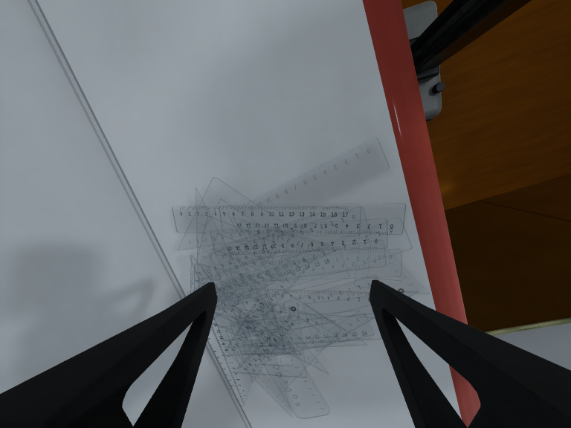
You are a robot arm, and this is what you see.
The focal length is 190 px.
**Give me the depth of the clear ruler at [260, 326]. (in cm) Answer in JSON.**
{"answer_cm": 20.8}

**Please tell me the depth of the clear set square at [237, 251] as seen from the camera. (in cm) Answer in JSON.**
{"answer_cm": 19.0}

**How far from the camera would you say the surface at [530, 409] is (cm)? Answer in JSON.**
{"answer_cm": 4.0}

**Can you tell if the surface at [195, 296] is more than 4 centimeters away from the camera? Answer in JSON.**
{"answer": true}

